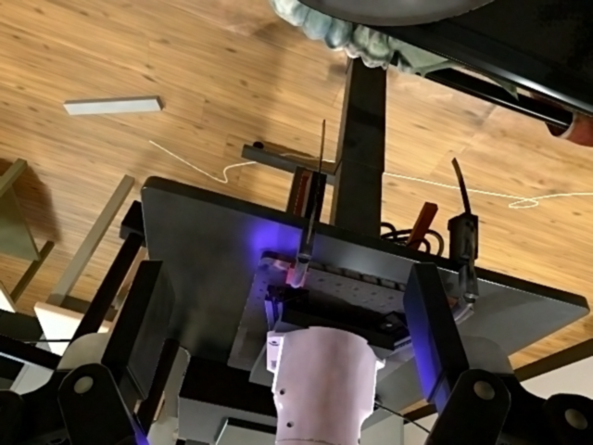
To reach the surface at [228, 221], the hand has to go left.
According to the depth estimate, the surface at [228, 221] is 48.4cm from the camera.
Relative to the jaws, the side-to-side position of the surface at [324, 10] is 2.7cm right.
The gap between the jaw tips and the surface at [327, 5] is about 28.0cm.
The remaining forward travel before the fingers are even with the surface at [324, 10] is 27.7cm.
